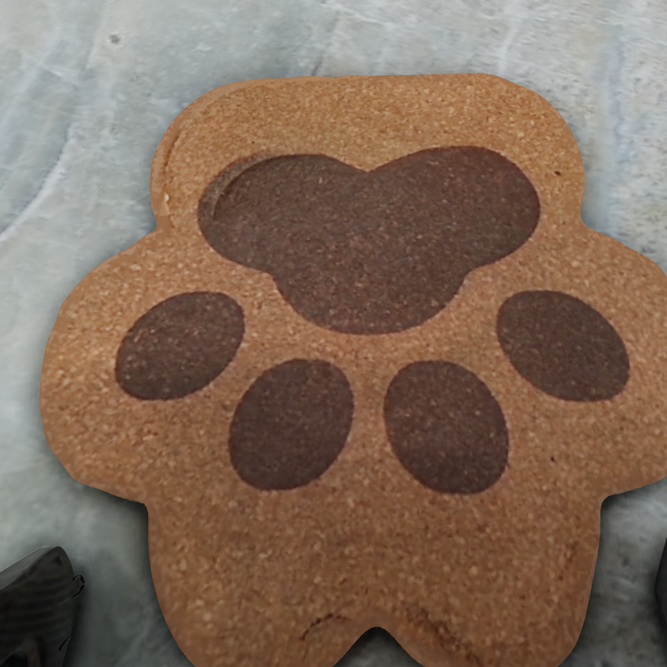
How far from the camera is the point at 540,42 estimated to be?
14.5 cm

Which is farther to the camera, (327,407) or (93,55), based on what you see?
(93,55)

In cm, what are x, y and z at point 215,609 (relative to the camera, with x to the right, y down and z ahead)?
(-1.8, 4.3, 9.2)

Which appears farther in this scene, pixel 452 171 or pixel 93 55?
pixel 93 55

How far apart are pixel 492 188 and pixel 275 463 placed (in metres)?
0.070

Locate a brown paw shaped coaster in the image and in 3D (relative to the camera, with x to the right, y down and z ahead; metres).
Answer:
(359, 448), at (0.004, 0.020, 0.101)

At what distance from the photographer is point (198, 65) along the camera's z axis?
0.483 ft

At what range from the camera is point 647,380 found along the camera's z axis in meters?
0.102

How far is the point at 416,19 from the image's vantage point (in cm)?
15.0

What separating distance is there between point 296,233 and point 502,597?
0.244 feet

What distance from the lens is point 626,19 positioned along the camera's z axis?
14.7cm

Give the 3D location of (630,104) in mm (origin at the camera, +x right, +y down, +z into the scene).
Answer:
(69, -53, 136)

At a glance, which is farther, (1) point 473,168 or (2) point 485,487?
(1) point 473,168

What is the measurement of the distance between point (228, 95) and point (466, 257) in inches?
2.59

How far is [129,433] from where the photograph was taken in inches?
4.08

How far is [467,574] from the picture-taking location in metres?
0.092

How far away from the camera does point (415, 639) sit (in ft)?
0.291

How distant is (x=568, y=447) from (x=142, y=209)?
9.9 cm
